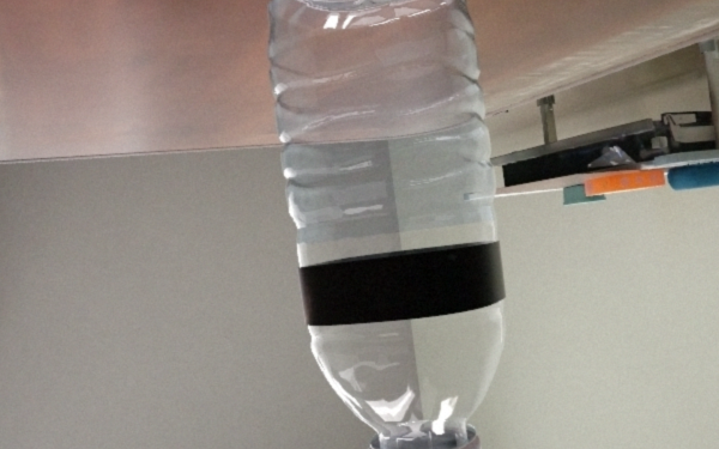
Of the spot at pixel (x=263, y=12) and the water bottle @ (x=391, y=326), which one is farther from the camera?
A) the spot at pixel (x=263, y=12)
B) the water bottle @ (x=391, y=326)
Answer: A
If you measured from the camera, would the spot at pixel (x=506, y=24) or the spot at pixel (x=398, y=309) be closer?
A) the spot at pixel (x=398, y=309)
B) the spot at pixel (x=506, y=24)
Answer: A
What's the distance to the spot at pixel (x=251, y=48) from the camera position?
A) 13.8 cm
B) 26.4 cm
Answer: B
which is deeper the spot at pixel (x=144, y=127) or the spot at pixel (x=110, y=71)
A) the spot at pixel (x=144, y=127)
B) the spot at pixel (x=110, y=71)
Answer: A
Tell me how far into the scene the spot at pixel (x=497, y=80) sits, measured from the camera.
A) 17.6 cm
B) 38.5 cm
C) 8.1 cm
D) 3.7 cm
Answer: B
